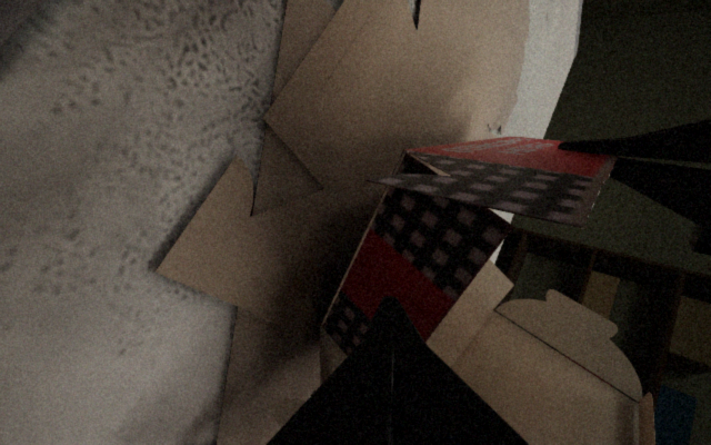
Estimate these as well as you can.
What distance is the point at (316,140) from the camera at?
That's 18.5 cm.
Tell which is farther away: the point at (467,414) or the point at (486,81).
I think the point at (486,81).
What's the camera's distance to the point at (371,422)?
Somewhere near 5.2 cm.
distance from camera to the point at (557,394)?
Around 26.7 cm.
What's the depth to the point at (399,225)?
17.0 cm from the camera.
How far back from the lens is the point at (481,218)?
I'd estimate 14.2 cm.
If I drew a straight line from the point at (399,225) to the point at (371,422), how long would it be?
Roughly 12.4 cm.
